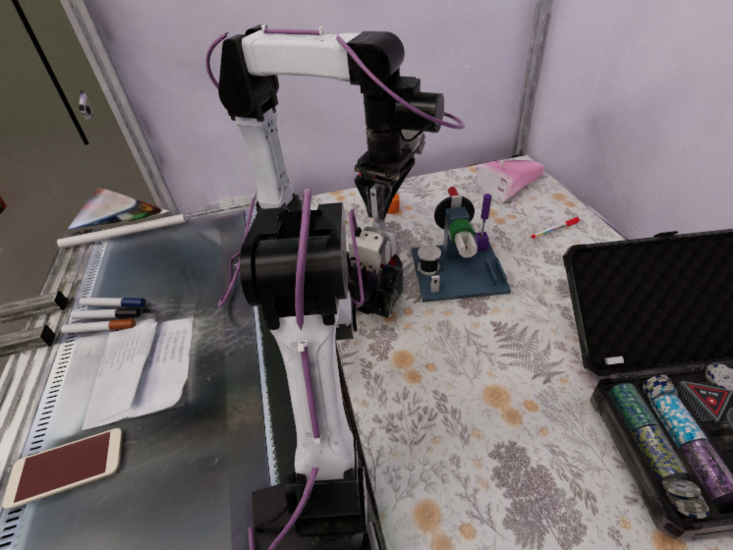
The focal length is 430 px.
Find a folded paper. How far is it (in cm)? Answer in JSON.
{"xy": [135, 370], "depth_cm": 78.4}
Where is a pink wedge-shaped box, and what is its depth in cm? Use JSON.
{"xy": [496, 176], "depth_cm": 110.6}
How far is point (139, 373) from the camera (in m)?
0.782
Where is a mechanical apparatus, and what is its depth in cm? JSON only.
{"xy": [438, 271], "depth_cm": 93.5}
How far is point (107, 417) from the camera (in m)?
0.723
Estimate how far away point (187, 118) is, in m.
1.056
